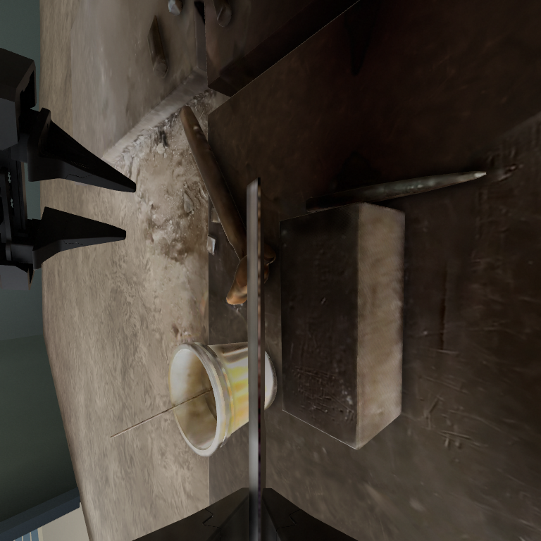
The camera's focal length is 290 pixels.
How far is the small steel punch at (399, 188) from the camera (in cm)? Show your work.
True size ≈ 13.5 cm
Opposite edges: (305, 207), (486, 171)
Size in the image = √((486 − 305)² + (207 − 171)²) = 185 px
Distance from the camera = focal length × true size ÷ size in the image = 290 × 13.5 ÷ 185 = 21.2 cm
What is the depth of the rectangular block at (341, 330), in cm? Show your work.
True size ≈ 15.2 cm
Opposite edges: (341, 205), (341, 442)
Size in the image = 442 − 205 = 237 px
Distance from the camera = focal length × true size ÷ size in the image = 290 × 15.2 ÷ 237 = 18.6 cm
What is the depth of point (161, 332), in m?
0.674
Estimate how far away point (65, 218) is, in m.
0.276
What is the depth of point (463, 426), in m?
0.194
